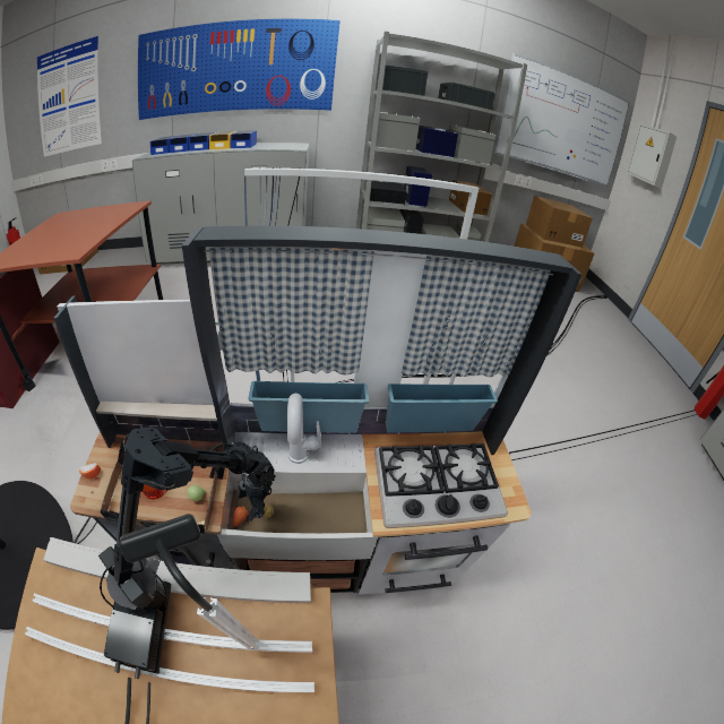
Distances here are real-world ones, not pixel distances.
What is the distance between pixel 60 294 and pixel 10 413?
738 millimetres

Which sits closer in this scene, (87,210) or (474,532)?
(474,532)

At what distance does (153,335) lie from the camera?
2.101 feet

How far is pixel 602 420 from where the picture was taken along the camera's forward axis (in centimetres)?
180.4

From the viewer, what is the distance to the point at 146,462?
399 mm

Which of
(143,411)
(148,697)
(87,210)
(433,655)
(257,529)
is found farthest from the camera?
(87,210)

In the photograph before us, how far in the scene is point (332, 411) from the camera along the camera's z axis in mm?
801

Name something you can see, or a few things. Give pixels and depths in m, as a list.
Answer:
- tap spout (293, 416): 0.673 m
- shallow open box (118, 464): 0.740 m

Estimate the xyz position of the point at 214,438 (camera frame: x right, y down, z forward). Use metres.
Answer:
(-0.360, 0.186, 0.853)

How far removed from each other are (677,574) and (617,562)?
1.256 feet

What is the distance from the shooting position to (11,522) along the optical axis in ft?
3.043

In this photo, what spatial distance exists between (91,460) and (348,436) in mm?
676

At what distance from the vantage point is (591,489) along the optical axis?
1.443m

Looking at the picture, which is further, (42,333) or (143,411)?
(42,333)

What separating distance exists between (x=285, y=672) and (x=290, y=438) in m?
0.449

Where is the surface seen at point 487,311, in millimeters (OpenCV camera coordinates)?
(246, -99, 704)

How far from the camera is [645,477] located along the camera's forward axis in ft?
4.895

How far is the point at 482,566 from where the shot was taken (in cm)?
116.7
